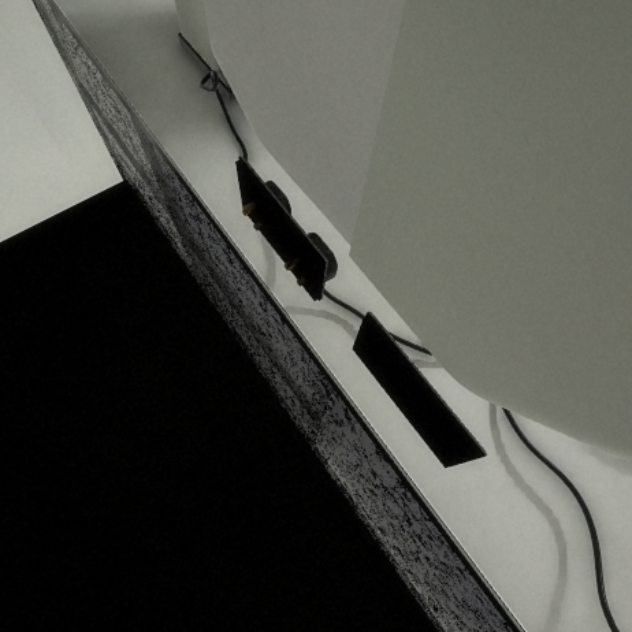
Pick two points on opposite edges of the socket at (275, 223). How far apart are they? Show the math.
Real size: about 14.8 cm
Edges: (236, 172), (324, 285)
Apparent size = sqrt((324 - 236)^2 + (285 - 172)^2) = 143 px
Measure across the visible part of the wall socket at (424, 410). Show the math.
Real size: about 14.0 cm
Edges: (359, 329), (467, 462)
Apparent size = sqrt((467 - 359)^2 + (462 - 329)^2) = 171 px
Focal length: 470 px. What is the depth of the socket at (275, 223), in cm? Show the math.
Distance = focal length * real size / apparent size = 470 * 14.8 / 143 = 48.6 cm
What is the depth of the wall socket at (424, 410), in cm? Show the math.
Distance = focal length * real size / apparent size = 470 * 14.0 / 171 = 38.5 cm
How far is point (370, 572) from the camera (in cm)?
133.8
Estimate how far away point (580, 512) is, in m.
0.578
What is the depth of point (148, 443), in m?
1.457
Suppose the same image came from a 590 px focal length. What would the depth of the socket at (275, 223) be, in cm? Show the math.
Distance = focal length * real size / apparent size = 590 * 14.8 / 143 = 61.1 cm
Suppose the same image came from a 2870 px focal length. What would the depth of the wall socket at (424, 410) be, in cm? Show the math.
Distance = focal length * real size / apparent size = 2870 * 14.0 / 171 = 235.0 cm
